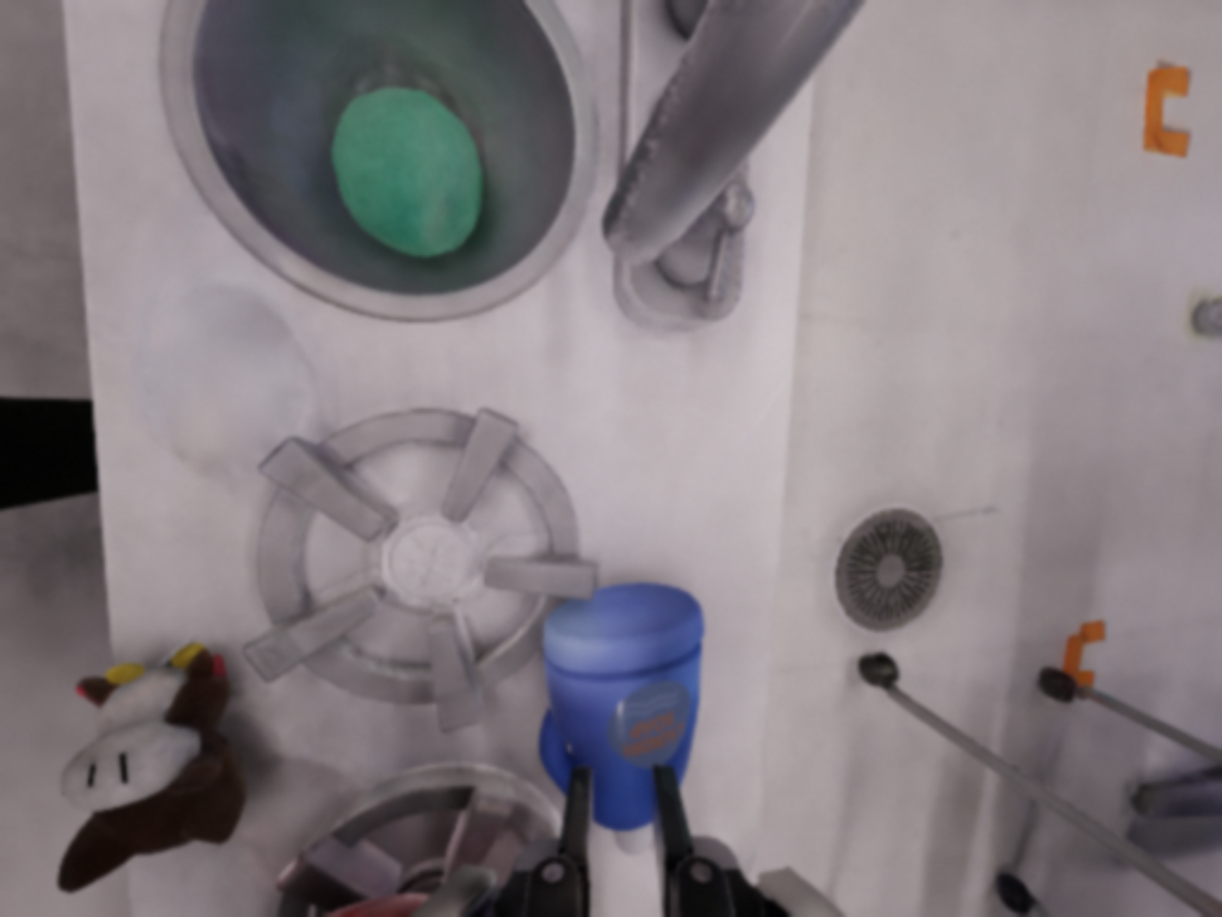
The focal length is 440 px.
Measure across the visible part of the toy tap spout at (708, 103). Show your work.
True span ≈ 1.8 cm
Endpoints: (671, 76), (760, 143)
Span in pixels = √((760 - 671)² + (143 - 76)²) = 111 px
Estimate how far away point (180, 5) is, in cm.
16.1
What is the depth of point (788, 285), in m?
0.225
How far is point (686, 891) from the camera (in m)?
0.096
